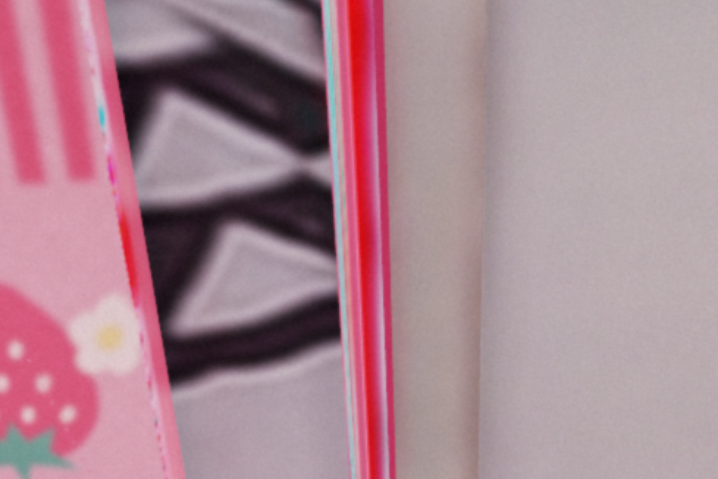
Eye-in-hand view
[INFO] TCP correction for pixel (680, 137): Right by 5.4 cm, up by 2.5 cm
[INFO] the pink pencil case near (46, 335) lateral side relative to the gripper: Left
[INFO] axial distance tip to the pink pencil case: 6.2 cm
